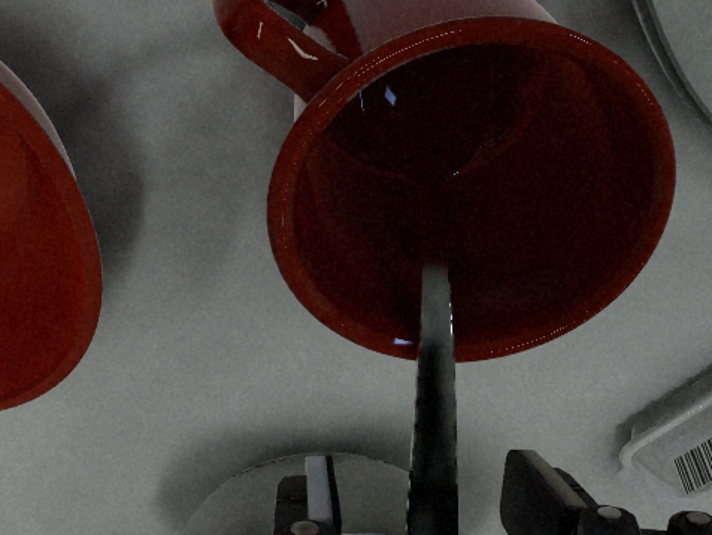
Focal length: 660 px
(1) How long would a straight line from point (418, 480) to the plastic container located at (690, 396) be in cm? Number only.
Solution: 22.3
(2) Work out which of point (167, 398) and point (23, 241) is closer to the camera.
Solution: point (23, 241)
(3) Which is the closer of the two, point (656, 47) or point (621, 332)?
Solution: point (656, 47)
(4) What's the range from the camera to the plastic container located at (690, 396) in cm? Number only.
Solution: 31.3
(5) Determine the distance from point (23, 241) to point (621, 332). Measure in cm. Number only.
Solution: 25.7
(6) For this photo, is point (418, 480) or point (220, 523) closer to the camera?
Solution: point (418, 480)
